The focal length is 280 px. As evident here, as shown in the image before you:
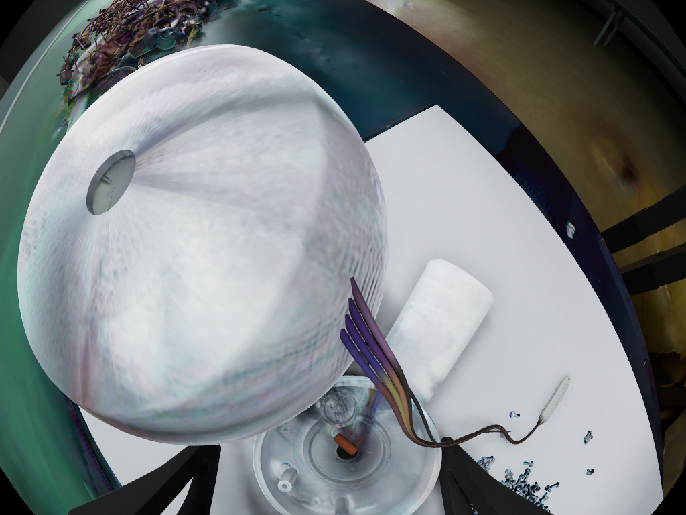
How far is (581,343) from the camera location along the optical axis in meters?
0.124

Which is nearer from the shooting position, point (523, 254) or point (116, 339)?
point (116, 339)

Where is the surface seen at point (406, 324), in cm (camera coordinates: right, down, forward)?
(2.8, 2.9, 11.7)

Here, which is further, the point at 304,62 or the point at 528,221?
the point at 304,62

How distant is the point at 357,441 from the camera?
0.360 feet

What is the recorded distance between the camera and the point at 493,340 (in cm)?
12.9

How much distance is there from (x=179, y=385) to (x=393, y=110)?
7.73 inches

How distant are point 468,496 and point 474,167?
0.570ft

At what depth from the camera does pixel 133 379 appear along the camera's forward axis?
0.028 m

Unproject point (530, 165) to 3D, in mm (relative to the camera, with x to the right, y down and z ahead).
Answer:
(136, -66, 162)

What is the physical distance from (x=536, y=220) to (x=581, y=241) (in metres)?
0.047

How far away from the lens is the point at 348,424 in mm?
107

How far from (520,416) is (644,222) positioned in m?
0.484

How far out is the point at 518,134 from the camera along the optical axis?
170 mm

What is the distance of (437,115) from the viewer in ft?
0.558

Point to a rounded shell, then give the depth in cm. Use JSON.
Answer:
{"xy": [266, 222], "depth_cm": 3.4}

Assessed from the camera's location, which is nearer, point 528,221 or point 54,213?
point 54,213

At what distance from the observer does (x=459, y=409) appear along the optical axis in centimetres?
11.9
